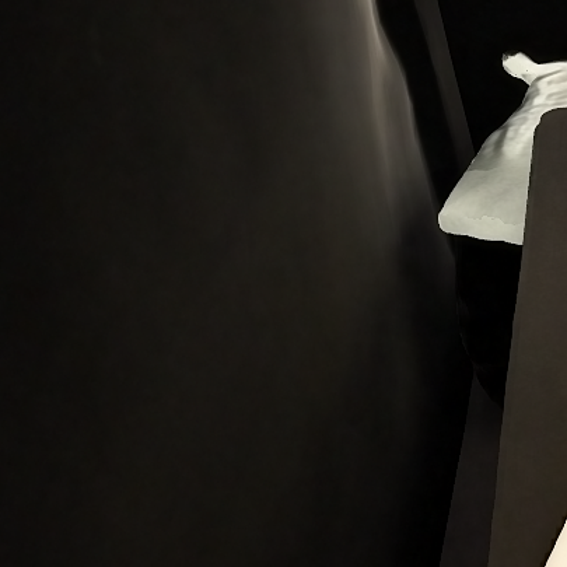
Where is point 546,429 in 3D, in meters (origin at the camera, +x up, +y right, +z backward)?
(-0.112, 0.203, -0.763)

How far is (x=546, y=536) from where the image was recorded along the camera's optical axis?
692mm

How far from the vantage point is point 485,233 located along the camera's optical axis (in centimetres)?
133.8

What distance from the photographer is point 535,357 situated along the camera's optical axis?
2.700 feet

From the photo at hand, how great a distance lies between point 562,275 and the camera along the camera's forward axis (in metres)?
0.892

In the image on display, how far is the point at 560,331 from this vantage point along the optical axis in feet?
2.752

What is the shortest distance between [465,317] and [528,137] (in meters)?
0.331

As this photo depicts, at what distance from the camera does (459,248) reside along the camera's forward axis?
5.174 feet

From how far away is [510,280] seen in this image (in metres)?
1.511

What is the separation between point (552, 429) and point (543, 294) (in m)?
0.156

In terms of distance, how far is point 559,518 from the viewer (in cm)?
70.0

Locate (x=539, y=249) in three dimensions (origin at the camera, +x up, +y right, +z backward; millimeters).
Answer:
(31, 241, -926)

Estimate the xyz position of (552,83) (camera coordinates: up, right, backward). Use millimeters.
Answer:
(314, 423, -1543)

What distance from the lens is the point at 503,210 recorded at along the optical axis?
1.318 metres
